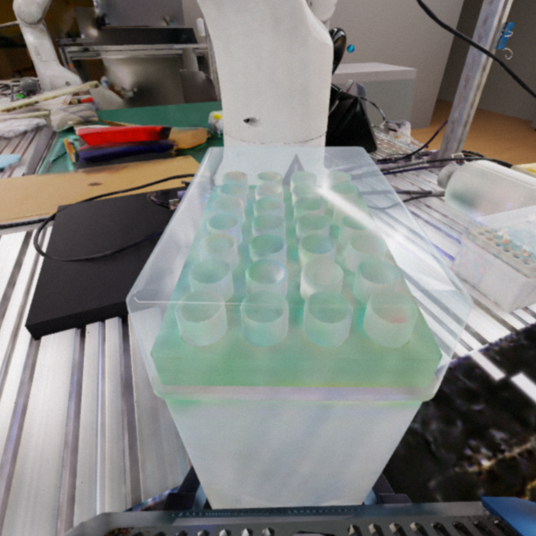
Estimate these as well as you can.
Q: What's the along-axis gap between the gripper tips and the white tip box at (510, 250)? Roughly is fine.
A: The white tip box at (510, 250) is 5 in ahead.
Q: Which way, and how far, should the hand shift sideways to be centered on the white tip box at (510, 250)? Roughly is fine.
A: 9 in right or so.
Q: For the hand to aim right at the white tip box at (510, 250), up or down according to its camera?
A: Looks like up.
